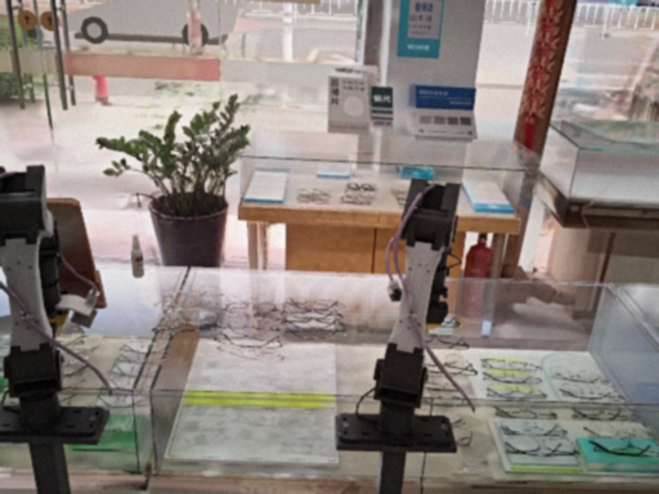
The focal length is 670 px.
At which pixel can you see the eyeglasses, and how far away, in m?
(270, 351), 1.397 m

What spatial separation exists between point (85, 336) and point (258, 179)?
1.83 metres

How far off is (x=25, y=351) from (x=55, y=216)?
0.43 meters

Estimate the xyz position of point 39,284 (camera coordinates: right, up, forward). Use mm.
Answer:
(-478, -63, 1105)

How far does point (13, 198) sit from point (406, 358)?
2.247ft

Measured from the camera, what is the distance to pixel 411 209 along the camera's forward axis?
118.8 centimetres

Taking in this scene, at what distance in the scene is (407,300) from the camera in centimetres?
116.9

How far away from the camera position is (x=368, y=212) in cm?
289.9

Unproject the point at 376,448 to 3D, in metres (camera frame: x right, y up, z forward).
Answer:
(0.082, -0.350, 1.165)

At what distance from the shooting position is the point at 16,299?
3.502 ft

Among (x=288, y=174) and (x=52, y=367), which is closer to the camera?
(x=52, y=367)

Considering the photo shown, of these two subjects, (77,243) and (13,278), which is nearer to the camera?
(13,278)

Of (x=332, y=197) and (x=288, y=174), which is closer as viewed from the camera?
(x=332, y=197)

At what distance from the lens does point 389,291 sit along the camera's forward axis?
5.016 feet

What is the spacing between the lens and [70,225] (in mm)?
1476

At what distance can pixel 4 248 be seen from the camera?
1.05 m

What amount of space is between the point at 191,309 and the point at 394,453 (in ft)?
2.01

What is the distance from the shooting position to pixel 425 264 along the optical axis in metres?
1.18
